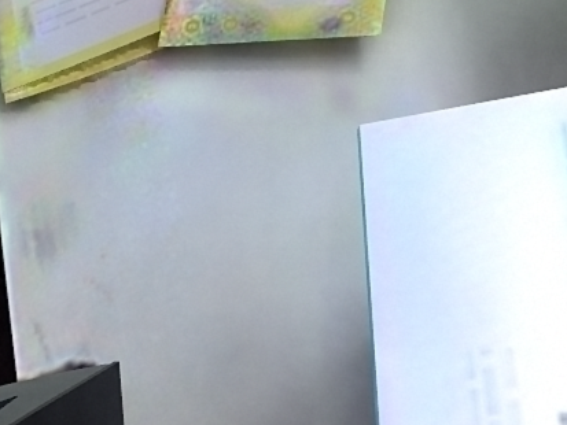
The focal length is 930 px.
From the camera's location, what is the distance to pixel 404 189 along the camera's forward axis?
0.172 m

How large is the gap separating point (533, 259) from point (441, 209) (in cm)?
1.9

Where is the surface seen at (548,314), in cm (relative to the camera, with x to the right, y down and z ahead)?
(4.4, 1.7, 15.4)

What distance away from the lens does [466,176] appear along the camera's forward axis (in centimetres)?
16.9

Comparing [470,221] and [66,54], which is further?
[66,54]

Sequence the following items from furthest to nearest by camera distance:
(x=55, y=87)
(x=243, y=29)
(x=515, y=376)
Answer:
1. (x=55, y=87)
2. (x=243, y=29)
3. (x=515, y=376)

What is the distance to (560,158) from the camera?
0.537ft

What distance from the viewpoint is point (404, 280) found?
165 millimetres

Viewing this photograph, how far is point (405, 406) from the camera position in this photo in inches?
6.13

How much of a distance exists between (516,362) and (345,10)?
166 millimetres

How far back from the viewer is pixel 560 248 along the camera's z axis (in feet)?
0.516

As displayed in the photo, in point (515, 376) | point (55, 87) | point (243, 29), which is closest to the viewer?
point (515, 376)

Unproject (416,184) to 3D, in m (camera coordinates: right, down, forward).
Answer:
(0.025, -0.005, 0.171)

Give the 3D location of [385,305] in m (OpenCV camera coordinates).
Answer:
(0.018, 0.016, 0.164)

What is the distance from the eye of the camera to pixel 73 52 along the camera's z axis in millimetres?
327

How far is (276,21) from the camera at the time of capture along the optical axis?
30.0 centimetres

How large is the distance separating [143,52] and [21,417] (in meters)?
0.238

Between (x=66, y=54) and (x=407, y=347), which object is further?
(x=66, y=54)

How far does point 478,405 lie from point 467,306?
17 mm

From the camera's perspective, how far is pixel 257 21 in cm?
30.2

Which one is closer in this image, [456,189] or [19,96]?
[456,189]

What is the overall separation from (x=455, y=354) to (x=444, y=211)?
27 millimetres

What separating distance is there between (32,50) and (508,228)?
22.0cm
